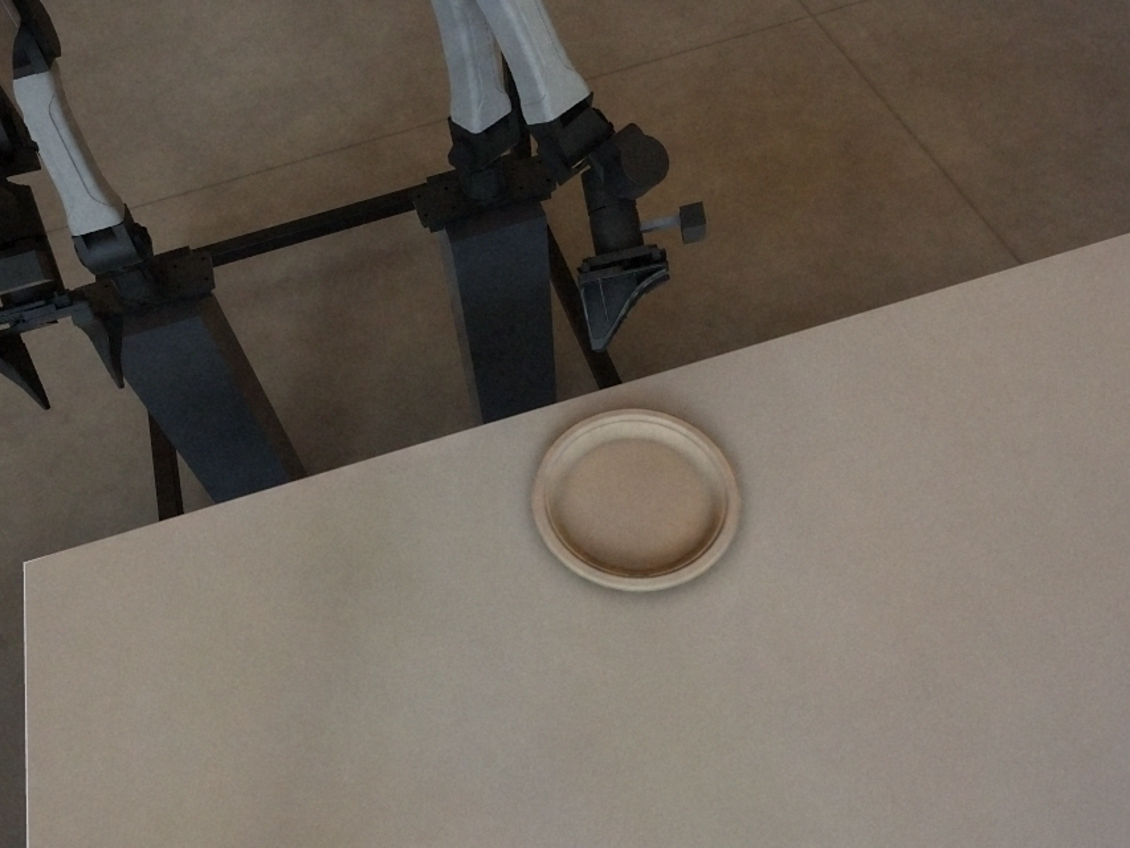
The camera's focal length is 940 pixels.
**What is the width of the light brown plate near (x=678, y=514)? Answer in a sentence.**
The width of the light brown plate near (x=678, y=514) is 22.9cm.

